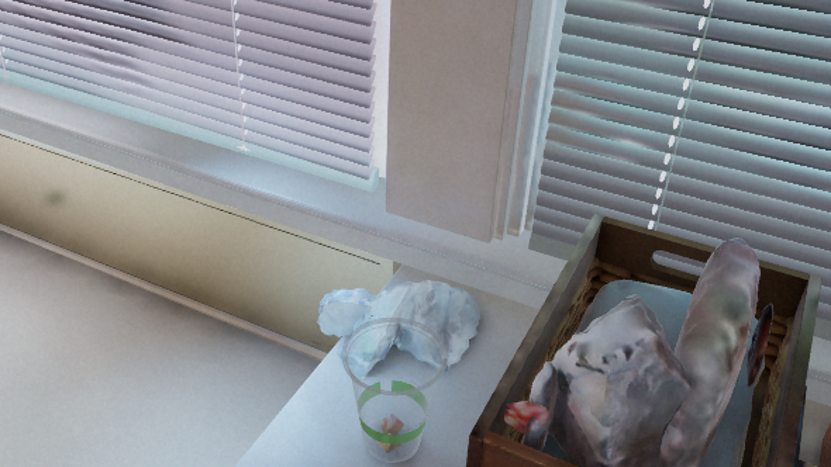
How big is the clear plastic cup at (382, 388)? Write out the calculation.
Physical size: about 11.9 cm
Endpoints: (364, 442), (407, 319)
Size in pixels = sqrt((407 - 364)^2 + (442 - 319)^2) = 130 px
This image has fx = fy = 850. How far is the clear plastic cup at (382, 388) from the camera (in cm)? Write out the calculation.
Depth = focal length * physical size / size in pixels = 850 * 11.9 / 130 = 77.8 cm
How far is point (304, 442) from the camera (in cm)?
79.1
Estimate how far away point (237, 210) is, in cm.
111.6
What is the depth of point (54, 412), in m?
1.090
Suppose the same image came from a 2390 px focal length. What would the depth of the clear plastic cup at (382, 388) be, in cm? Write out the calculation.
Depth = focal length * physical size / size in pixels = 2390 * 11.9 / 130 = 218.8 cm
